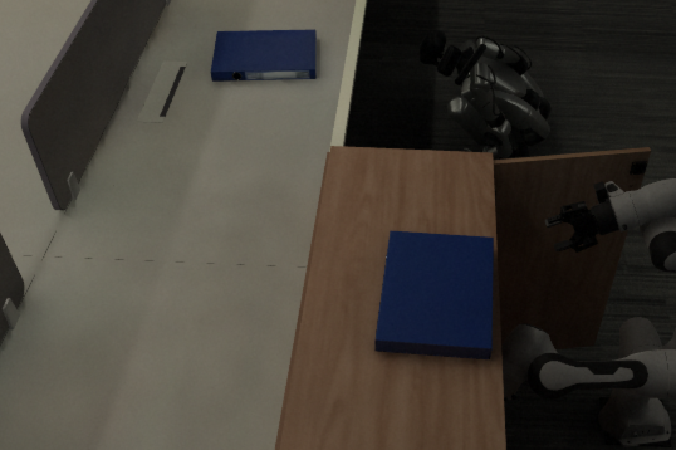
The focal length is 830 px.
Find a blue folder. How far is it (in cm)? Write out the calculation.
Location: (432, 270)
Edge pixels: (382, 291), (492, 298)
Span in pixels = √((492 - 382)² + (298 - 291)²) = 110 px
Real span ≈ 22.9 cm
Distance from the camera = focal length · real span / span in pixels = 830 · 22.9 / 110 = 172.8 cm
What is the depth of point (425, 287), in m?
1.74
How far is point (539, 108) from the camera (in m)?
3.48
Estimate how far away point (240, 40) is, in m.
2.64
